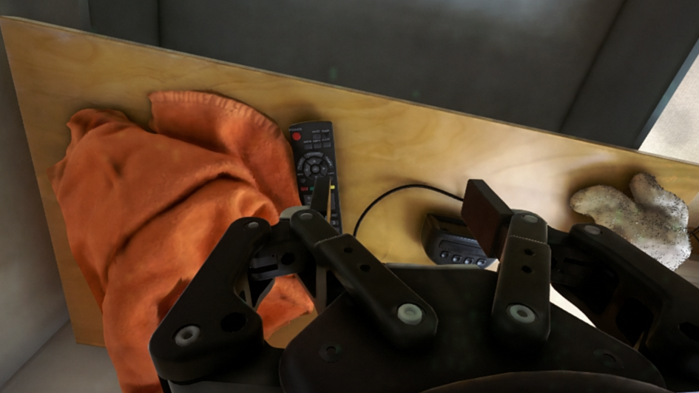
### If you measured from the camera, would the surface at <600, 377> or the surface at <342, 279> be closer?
the surface at <600, 377>

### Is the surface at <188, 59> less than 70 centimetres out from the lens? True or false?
true

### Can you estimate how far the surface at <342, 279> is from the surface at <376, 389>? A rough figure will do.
approximately 3 centimetres

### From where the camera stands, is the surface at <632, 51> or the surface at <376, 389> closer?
the surface at <376, 389>

